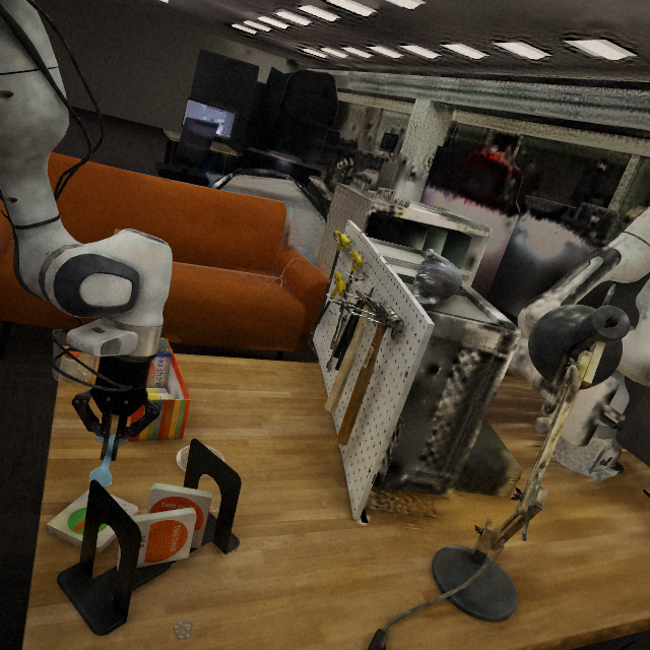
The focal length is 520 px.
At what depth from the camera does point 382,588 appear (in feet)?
2.759

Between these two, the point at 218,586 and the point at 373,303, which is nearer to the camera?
the point at 218,586

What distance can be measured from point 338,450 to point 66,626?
632mm

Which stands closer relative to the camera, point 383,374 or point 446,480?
point 383,374

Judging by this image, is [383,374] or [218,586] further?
[383,374]

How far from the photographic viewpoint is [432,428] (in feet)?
3.431

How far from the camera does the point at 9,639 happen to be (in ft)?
4.358

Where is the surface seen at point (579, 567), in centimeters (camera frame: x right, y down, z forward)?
(49.6, 47.3, 101.9)

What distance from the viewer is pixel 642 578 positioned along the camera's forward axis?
3.409ft

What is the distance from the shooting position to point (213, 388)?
1.270 m

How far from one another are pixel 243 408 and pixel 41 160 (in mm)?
703

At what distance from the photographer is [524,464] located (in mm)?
1332

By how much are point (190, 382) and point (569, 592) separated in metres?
0.902

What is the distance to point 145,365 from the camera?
0.794 meters

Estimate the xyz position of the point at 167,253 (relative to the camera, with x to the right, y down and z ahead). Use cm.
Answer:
(-23.2, -10.5, 76.8)

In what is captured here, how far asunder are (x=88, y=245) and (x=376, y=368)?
1.907 ft

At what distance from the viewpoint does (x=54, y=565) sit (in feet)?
2.380
